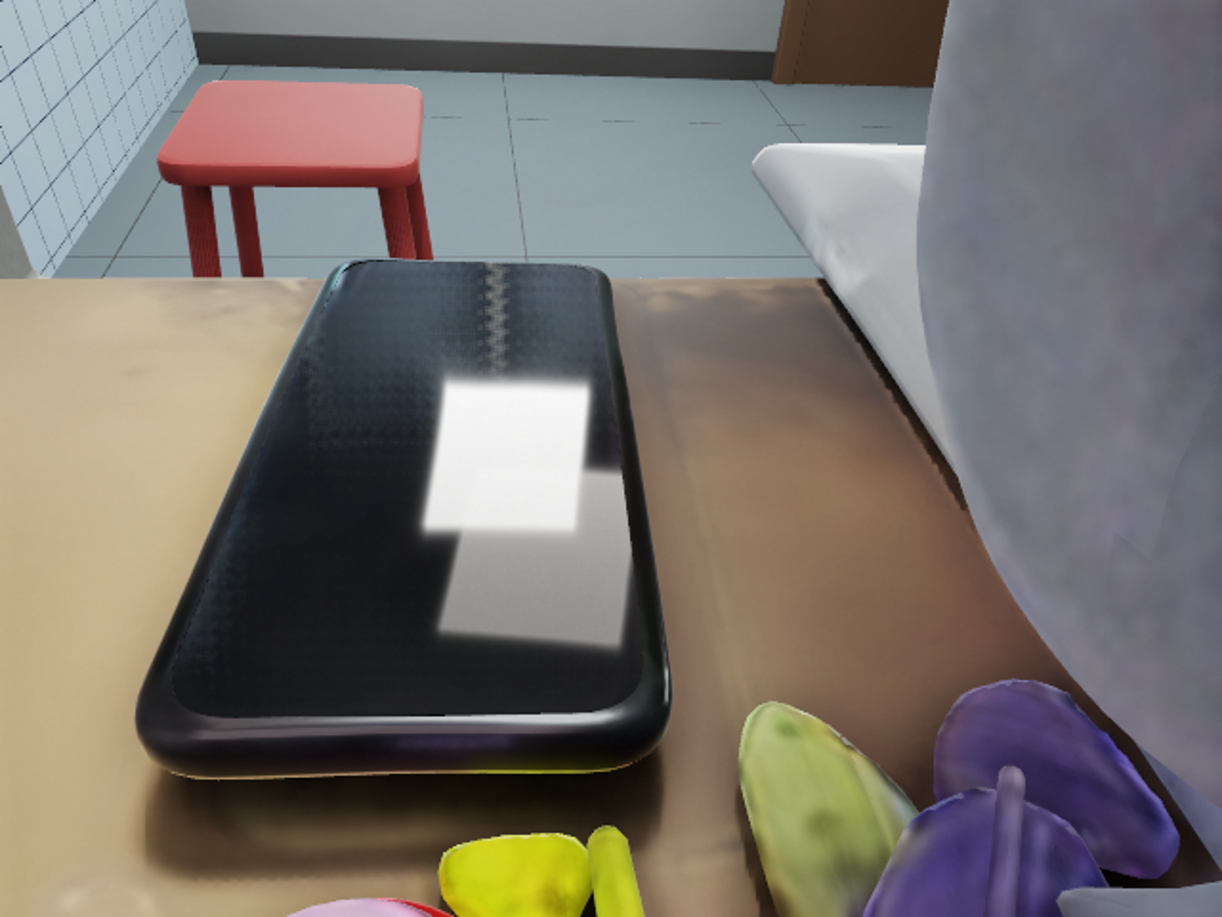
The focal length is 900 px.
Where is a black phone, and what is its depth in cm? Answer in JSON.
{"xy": [403, 404], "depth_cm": 19.8}
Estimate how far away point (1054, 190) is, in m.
0.085
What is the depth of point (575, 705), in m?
0.133
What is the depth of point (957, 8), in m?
0.093
